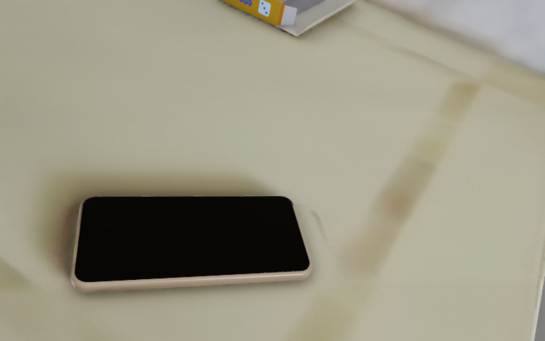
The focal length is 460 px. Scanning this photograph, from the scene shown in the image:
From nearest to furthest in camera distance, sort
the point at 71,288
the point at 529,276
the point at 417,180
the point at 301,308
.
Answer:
the point at 71,288
the point at 301,308
the point at 529,276
the point at 417,180

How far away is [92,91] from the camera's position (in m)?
0.457

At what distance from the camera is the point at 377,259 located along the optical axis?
371 millimetres

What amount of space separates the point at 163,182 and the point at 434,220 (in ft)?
0.801

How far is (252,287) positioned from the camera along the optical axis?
32.8 cm

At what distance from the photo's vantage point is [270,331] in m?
0.306

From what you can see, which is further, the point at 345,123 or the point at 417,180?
the point at 345,123

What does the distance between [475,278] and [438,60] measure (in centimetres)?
40.3

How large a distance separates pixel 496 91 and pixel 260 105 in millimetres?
359

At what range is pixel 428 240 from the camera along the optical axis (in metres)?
0.399

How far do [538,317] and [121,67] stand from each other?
0.954m

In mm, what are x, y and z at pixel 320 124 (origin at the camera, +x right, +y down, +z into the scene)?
(52, -49, 496)

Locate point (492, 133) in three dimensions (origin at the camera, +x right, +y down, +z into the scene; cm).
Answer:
(26.6, -4.5, 55.7)

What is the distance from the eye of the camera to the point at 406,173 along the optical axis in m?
0.463

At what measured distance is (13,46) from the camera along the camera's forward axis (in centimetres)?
48.7

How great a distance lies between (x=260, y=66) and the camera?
1.843 ft

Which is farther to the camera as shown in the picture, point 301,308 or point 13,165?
point 13,165

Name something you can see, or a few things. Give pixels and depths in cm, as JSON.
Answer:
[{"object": "black phone", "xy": [120, 244], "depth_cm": 32.0}]
